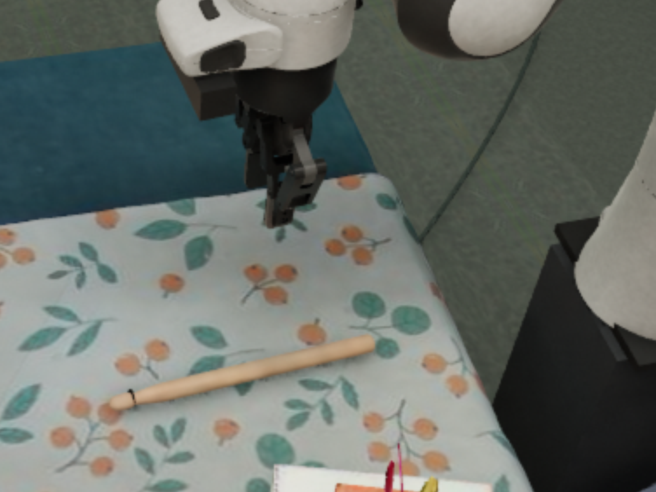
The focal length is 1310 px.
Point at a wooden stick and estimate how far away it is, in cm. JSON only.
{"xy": [280, 362], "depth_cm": 110.8}
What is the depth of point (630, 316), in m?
1.144
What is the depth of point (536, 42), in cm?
258.1
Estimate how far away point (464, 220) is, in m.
2.273
